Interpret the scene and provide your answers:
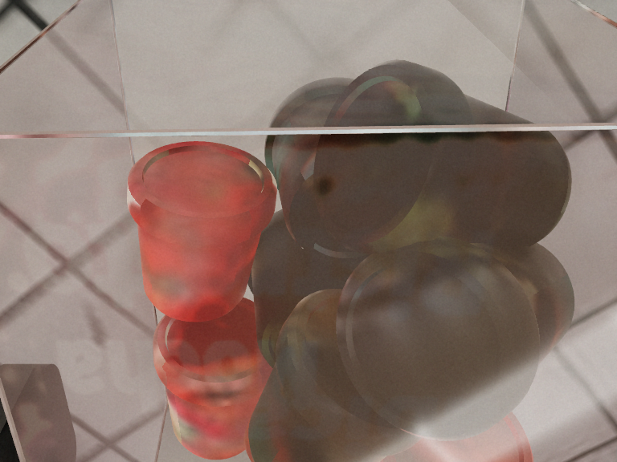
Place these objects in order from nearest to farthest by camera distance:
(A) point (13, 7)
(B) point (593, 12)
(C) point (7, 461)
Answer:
(C) point (7, 461) → (B) point (593, 12) → (A) point (13, 7)

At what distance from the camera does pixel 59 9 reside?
131 millimetres

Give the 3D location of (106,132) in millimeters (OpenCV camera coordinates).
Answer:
(-18, -9, 61)

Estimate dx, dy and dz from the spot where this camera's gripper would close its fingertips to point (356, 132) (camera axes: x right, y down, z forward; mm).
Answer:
(-2, -33, -45)

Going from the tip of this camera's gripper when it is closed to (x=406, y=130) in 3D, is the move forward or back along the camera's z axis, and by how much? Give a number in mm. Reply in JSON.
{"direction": "back", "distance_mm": 45}

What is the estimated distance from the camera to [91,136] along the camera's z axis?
0.062 metres

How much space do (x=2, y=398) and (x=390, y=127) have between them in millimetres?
53

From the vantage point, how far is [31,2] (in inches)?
5.14

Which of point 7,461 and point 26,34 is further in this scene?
point 26,34

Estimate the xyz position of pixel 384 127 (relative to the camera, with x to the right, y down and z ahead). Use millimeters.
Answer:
(7, -9, 62)

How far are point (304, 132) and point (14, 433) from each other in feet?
0.165

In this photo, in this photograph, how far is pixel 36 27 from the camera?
0.133 m

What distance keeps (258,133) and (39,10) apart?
0.091 m

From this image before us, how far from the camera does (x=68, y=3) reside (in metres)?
0.131

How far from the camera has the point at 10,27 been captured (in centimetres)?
13.3

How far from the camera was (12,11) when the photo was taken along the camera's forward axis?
0.431 ft

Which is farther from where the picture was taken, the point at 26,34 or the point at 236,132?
the point at 26,34

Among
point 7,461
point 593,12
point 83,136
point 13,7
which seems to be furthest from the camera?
point 13,7

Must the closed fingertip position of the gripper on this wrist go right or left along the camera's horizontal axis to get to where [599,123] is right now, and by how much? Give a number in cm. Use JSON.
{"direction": "right", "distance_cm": 2.1}

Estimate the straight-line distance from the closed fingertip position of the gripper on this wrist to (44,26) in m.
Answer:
0.090

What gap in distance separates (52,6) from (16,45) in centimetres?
1.1

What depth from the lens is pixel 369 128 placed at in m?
0.062

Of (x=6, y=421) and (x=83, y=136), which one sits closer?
(x=83, y=136)

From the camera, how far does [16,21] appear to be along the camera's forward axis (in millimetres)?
132

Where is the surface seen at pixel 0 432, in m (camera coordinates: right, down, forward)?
(-0.038, 0.025, 0.084)

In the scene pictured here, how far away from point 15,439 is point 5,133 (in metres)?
0.039
